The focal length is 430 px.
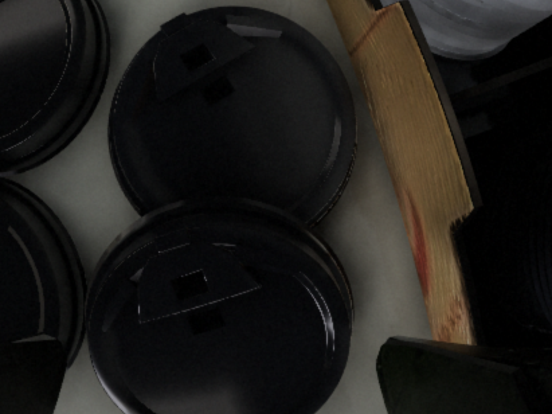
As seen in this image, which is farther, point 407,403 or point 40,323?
point 40,323

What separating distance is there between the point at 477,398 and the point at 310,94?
0.350ft

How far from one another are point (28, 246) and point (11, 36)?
7.6cm

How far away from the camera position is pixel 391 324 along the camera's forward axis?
16.0cm

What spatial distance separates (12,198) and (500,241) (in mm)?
180

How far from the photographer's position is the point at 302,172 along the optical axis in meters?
0.141

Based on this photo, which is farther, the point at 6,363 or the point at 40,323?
the point at 40,323

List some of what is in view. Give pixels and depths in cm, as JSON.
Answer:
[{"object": "black lid", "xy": [211, 325], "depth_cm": 12.8}]

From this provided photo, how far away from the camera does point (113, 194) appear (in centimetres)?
14.7

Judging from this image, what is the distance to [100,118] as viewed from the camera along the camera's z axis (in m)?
0.146

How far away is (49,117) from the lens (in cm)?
12.8

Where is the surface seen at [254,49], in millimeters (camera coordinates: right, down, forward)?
(-7, -53, 139)

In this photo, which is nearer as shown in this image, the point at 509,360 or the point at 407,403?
the point at 509,360

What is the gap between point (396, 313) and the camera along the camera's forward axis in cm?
16.0

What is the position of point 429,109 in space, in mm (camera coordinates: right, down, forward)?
(44, -27, 117)

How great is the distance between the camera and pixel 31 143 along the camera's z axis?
0.430ft

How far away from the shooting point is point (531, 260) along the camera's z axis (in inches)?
5.22

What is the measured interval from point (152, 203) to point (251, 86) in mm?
50
